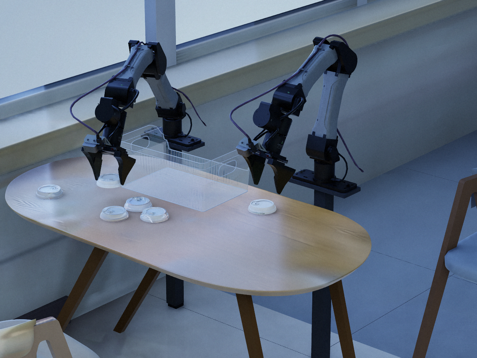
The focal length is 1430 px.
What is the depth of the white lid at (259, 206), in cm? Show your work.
Physical size ≈ 7.7 cm
Edge pixels: (248, 206), (275, 206)
Size in the image = 275 − 248 = 27 px
Distance = focal length × physical size / size in the image = 1430 × 7.7 / 27 = 407.8 cm
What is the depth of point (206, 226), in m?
3.987
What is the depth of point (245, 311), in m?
3.716
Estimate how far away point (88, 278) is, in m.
4.101
